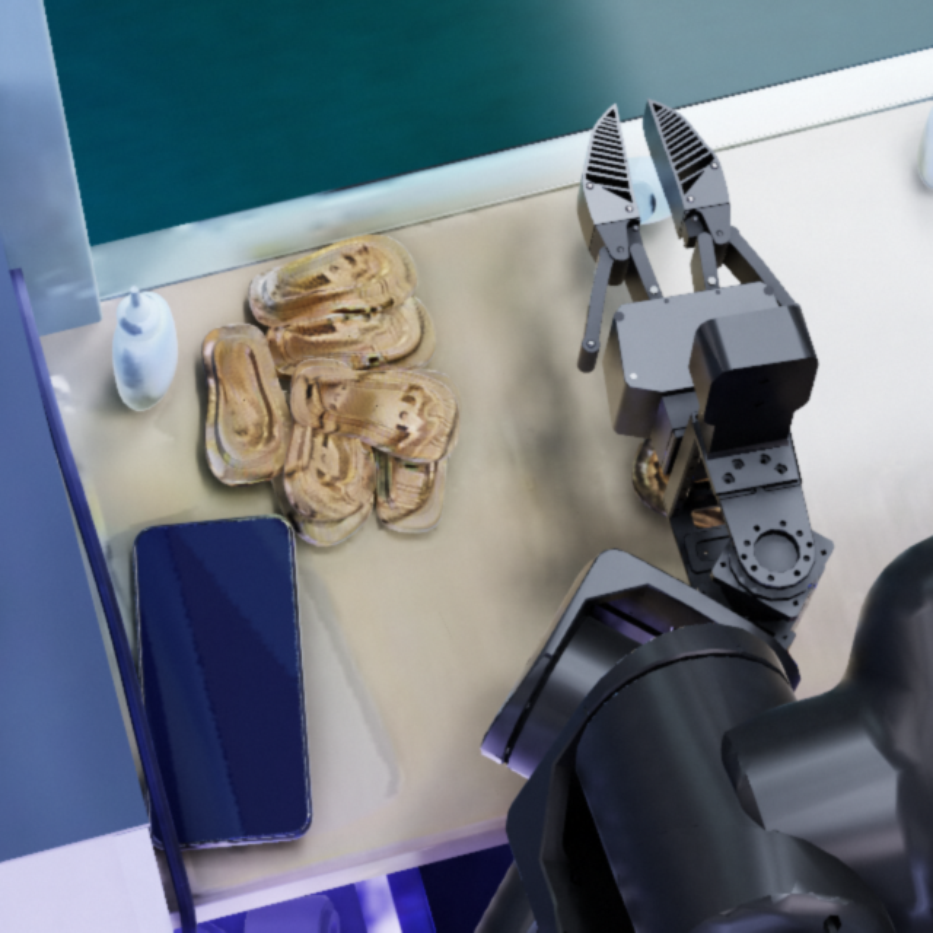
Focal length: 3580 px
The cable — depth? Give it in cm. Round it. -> 165
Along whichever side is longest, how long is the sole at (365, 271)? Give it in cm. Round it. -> 8
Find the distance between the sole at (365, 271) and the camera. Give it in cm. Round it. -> 177
